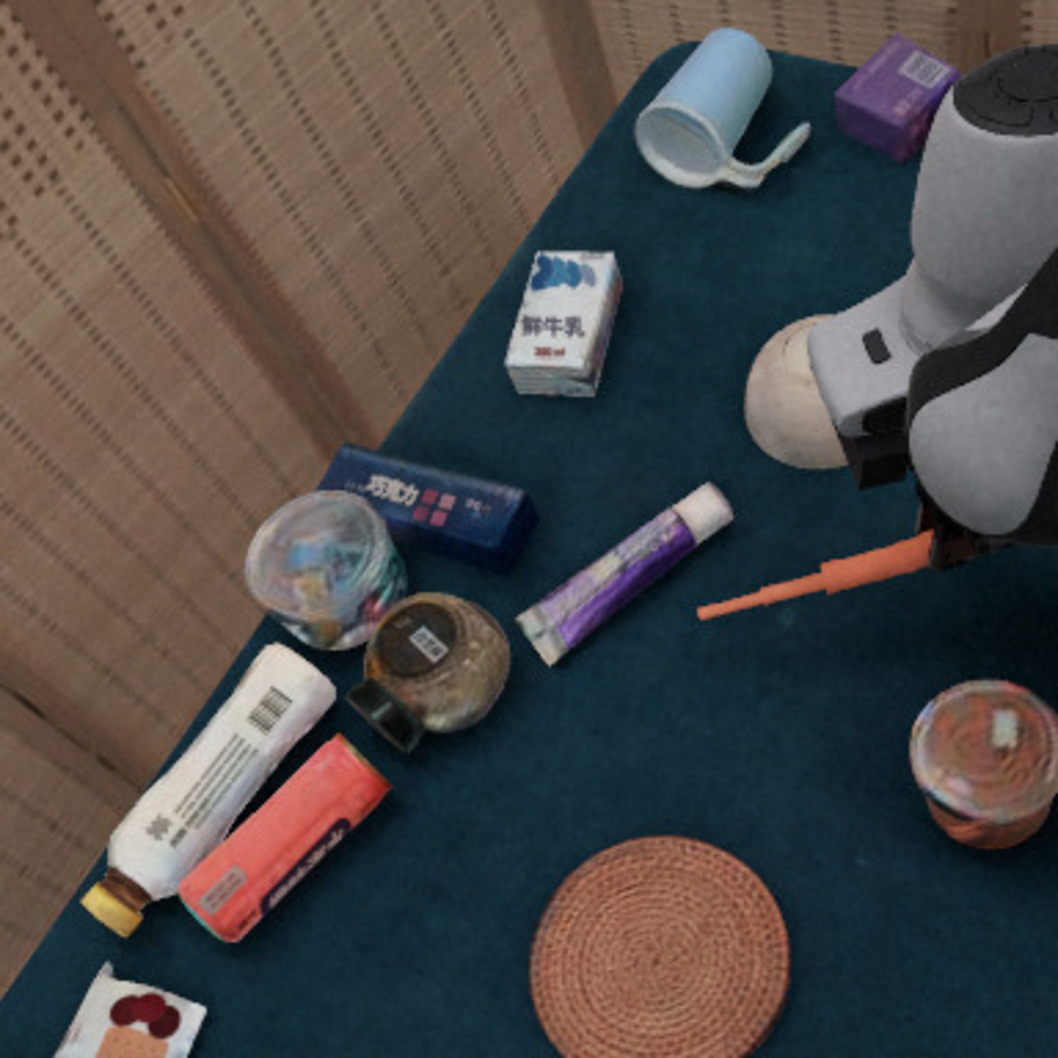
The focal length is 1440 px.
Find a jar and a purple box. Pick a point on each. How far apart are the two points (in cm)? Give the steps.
Jar: pixel (464, 643), depth ≈ 96.0 cm
Purple box: pixel (891, 111), depth ≈ 112.8 cm
Offset in the image plane ≈ 52.6 cm
Depth offset = 112.8 − 96.0 = 16.8 cm
Total distance = √(offset in the image plane² + depth offset²) = √(52.6² + 16.8²) = 55.2 cm
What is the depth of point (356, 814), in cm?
96.2
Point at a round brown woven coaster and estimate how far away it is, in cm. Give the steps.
Pixel: (690, 965)
Edge pixels: (570, 876), (749, 1054)
Span in the image = √((749 − 570)² + (1054 − 876)²) = 252 px
Real span ≈ 16.2 cm
Distance from the camera = focal length × real span ÷ span in the image = 1440 × 16.2 ÷ 252 = 92.6 cm
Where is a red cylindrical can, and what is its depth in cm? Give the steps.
Pixel: (268, 855)
Edge pixels: (198, 922), (366, 758)
Span in the image = √((366 − 198)² + (922 − 758)²) = 235 px
Real span ≈ 15.0 cm
Distance from the camera = focal length × real span ÷ span in the image = 1440 × 15.0 ÷ 235 = 91.9 cm
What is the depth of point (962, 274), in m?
0.654
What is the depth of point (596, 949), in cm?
90.3
